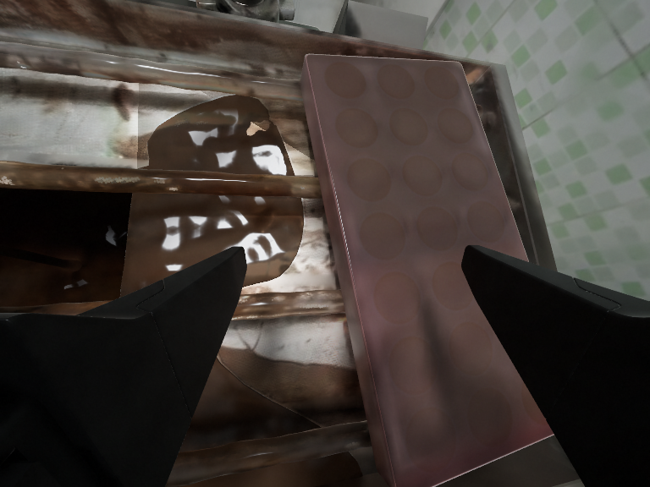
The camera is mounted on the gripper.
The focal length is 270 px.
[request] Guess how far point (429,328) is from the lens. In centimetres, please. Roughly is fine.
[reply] 16 cm from the camera.
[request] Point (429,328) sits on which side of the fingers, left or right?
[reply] My answer: right.
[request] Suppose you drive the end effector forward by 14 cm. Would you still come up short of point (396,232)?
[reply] no
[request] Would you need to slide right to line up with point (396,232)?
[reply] yes
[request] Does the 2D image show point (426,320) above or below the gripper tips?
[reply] Point (426,320) appears below the gripper tips in the 2D image.
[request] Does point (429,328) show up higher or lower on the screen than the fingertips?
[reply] Point (429,328) is lower in the image.
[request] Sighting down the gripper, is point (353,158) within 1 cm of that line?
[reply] no
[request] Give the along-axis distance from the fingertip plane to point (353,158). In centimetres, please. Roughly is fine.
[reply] I'd say 9 cm.
